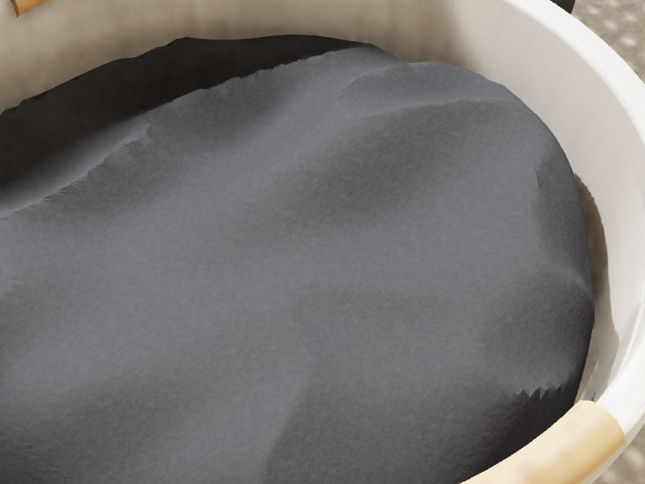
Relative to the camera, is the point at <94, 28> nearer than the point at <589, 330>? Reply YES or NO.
NO.

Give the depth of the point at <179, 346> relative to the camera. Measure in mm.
Around 503mm.

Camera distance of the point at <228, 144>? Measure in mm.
Estimated at 606mm.

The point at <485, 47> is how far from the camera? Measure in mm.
The camera is 670mm from the point at <485, 47>.

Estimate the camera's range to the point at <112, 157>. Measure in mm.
It's 570mm away.

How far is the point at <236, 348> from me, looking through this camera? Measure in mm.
That's 504mm.

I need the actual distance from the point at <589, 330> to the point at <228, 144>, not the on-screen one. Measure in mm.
About 206mm apart.

